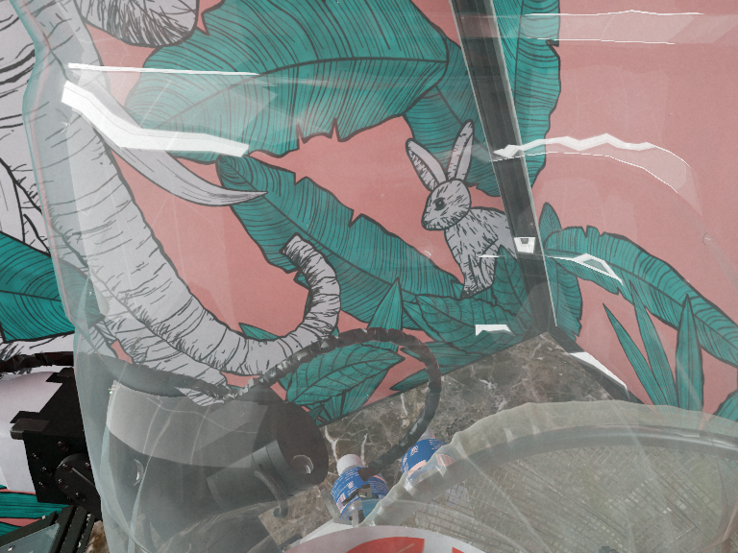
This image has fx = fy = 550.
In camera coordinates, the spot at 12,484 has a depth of 13.0 inches.
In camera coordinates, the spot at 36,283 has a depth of 27.1 inches.
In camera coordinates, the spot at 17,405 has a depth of 13.0 inches.
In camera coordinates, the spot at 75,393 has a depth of 13.6 inches.
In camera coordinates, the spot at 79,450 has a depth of 12.5 inches.
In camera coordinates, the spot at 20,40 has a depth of 22.9 inches.
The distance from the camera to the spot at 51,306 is 27.7 inches.
